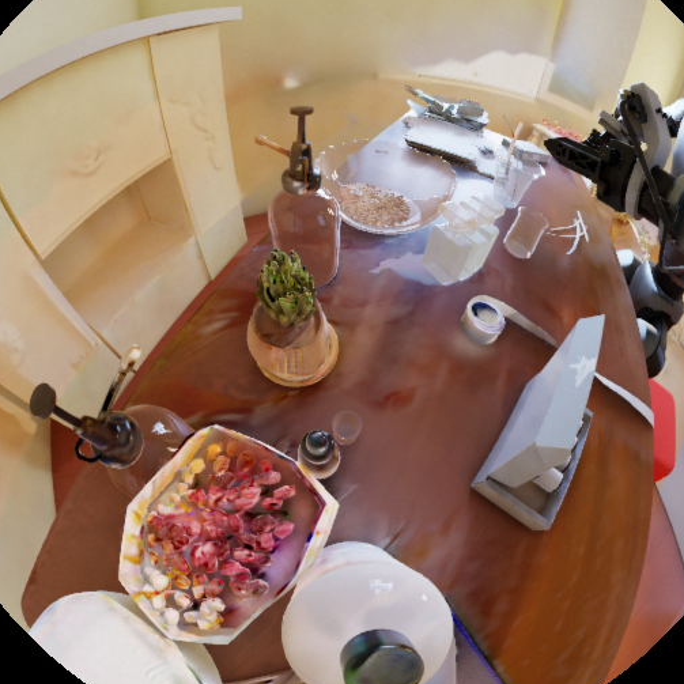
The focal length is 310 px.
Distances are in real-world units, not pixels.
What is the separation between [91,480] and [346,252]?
0.381 meters

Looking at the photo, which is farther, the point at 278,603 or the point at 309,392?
the point at 309,392

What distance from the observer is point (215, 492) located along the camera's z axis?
0.511 ft

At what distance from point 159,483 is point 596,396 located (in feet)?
1.400

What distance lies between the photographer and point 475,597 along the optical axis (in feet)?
0.576

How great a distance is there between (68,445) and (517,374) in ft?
4.535

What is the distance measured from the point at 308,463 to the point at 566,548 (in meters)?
0.258

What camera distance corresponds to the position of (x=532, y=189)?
526 millimetres

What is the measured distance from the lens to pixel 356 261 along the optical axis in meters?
0.362

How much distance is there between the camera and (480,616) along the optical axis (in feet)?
0.542

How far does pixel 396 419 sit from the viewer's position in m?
0.261

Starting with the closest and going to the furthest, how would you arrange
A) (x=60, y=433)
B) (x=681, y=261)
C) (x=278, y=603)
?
1. (x=278, y=603)
2. (x=681, y=261)
3. (x=60, y=433)

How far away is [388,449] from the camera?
0.811 feet

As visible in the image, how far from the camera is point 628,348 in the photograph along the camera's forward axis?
312mm

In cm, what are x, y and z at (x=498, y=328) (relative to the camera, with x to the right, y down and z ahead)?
(16.1, -1.2, 29.1)

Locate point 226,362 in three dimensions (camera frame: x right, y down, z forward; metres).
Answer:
(-0.111, 0.021, 0.282)

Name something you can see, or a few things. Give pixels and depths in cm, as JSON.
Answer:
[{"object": "white plastic bottle", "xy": [314, 633], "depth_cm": 8.0}, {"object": "potted green succulent", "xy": [283, 340], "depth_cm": 23.9}, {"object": "translucent scalloped bowl", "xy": [375, 212], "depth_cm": 33.0}, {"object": "grey cardboard box", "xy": [507, 483], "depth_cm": 19.6}]
